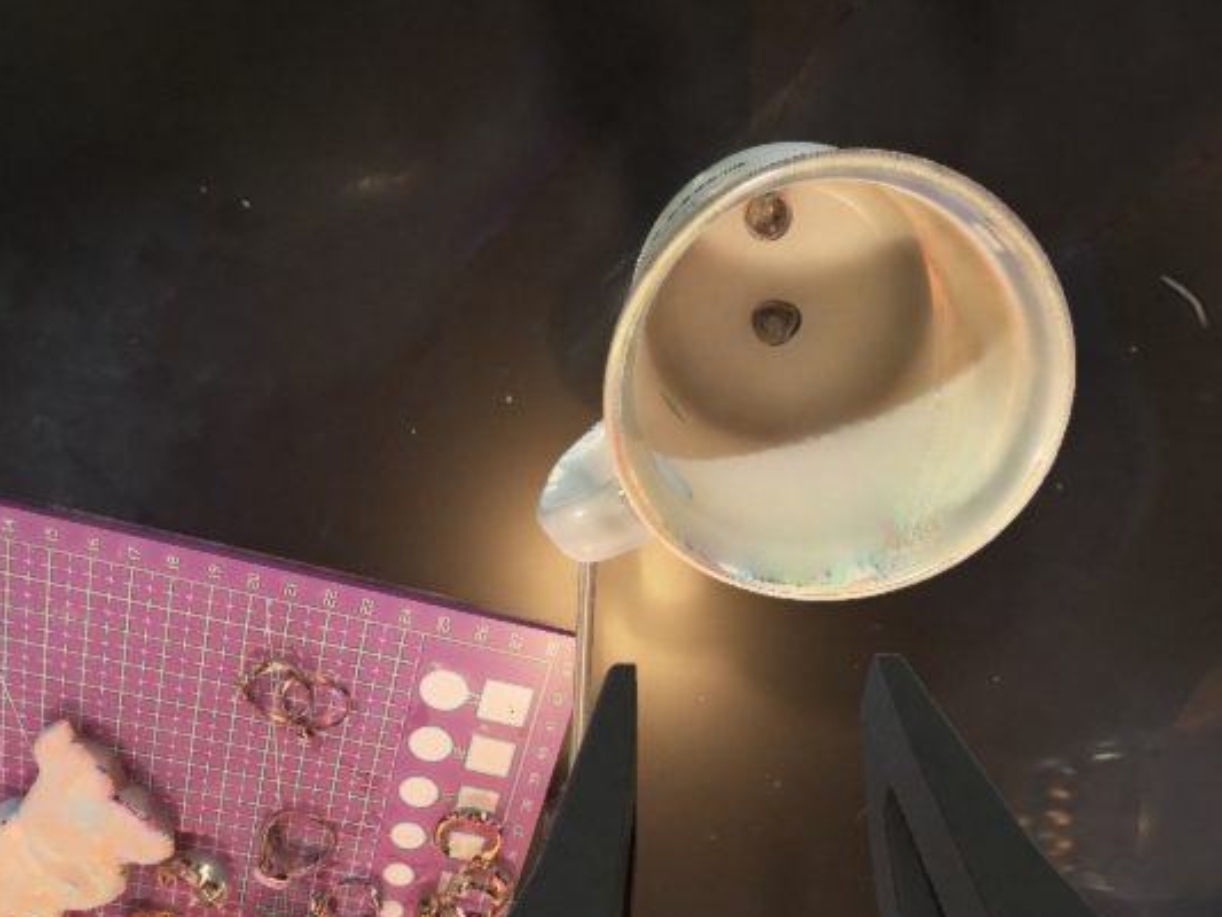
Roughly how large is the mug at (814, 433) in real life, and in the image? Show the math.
Physical size ≈ 7.8 cm
Edges: (750, 591), (928, 160)
Size in pixels = √((928 − 750)² + (591 − 160)²) = 466 px
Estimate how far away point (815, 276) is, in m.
0.217
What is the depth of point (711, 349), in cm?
22.3
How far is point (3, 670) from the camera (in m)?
0.254
